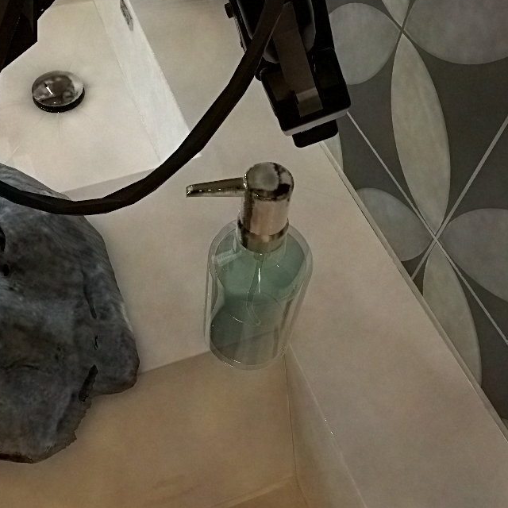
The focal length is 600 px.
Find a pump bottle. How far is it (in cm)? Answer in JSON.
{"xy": [265, 318], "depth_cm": 39.3}
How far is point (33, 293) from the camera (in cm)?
45.2
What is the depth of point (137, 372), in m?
0.467
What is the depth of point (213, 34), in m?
0.709
